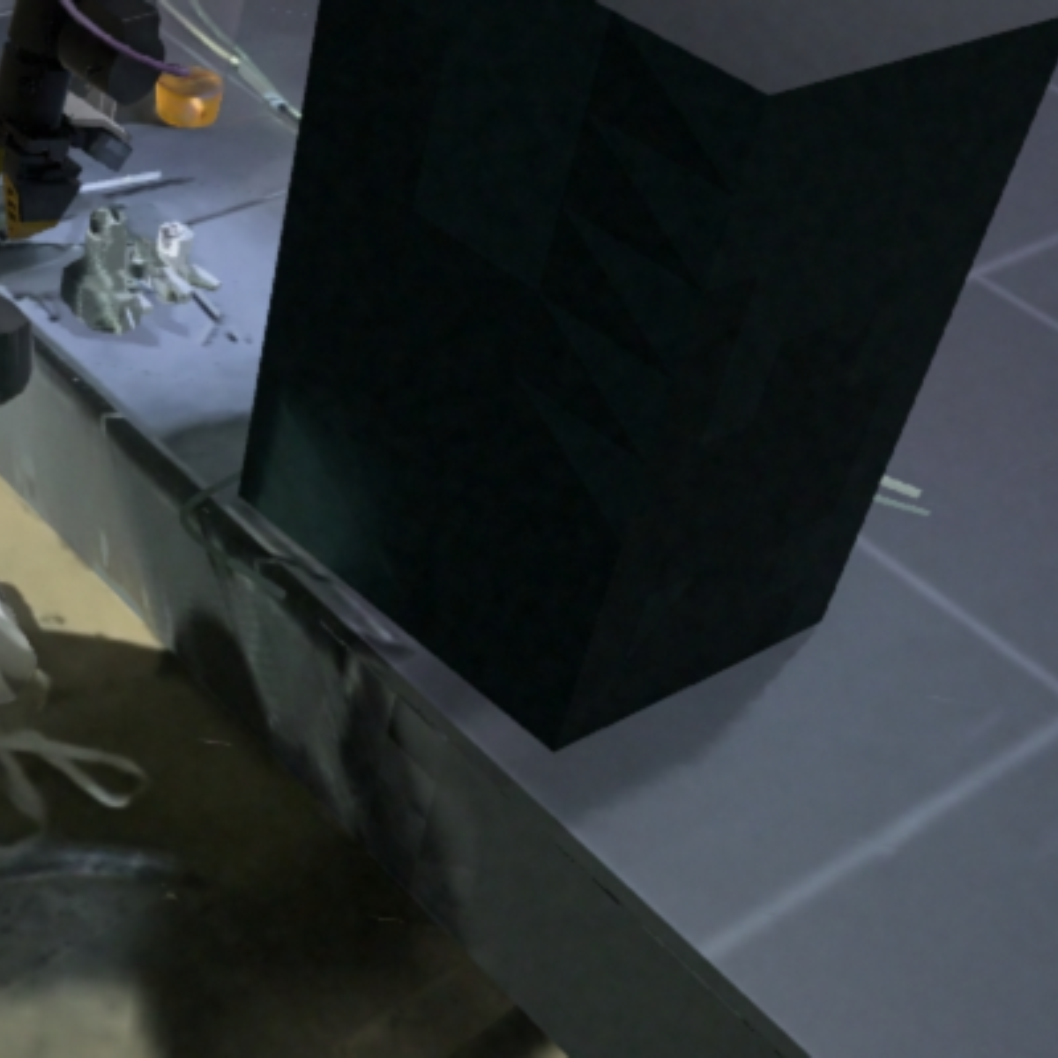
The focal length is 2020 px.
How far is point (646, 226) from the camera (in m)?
1.046
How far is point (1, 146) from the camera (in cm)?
155.0
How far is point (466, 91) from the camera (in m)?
1.107
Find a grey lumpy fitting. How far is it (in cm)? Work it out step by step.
Location: (91, 289)
Opposite edges: (61, 295), (192, 233)
Span in pixels = √((192 - 61)² + (295 - 233)²) = 145 px
Physical span ≈ 11.3 cm
Depth = focal length · physical span / span in pixels = 2020 · 11.3 / 145 = 157.4 cm
